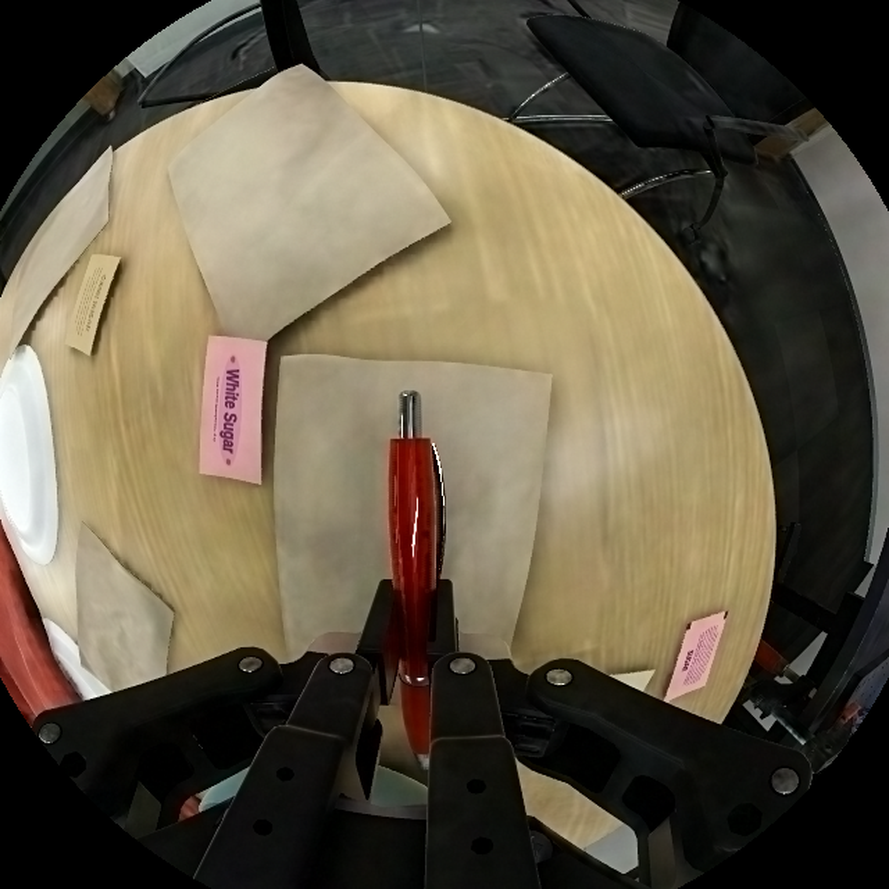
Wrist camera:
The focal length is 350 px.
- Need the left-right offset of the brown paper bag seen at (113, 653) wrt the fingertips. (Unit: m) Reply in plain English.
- Centering the tool tip on the brown paper bag seen at (113, 653) calls for a sideways translation of 0.241 m left.
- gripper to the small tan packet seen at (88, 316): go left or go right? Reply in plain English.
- In the photo, the small tan packet seen at (88, 316) is found to the left of the gripper.
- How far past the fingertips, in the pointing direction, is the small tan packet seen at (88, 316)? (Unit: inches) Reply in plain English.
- The forward distance from the fingertips along the tool axis to the small tan packet seen at (88, 316) is 1.0 in.
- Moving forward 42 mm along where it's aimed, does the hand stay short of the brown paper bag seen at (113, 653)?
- nope
